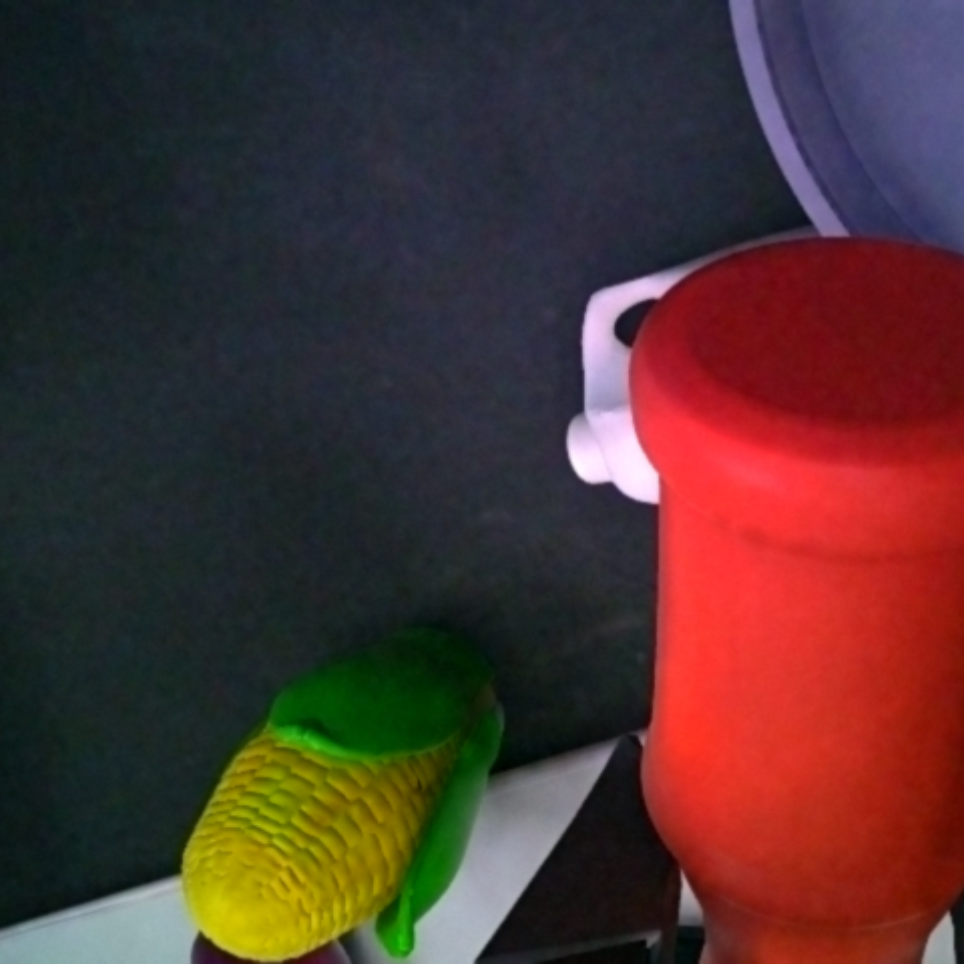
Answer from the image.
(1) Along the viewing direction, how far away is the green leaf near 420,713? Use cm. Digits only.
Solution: 29.1
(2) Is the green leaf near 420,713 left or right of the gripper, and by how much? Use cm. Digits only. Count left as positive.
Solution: +5.3
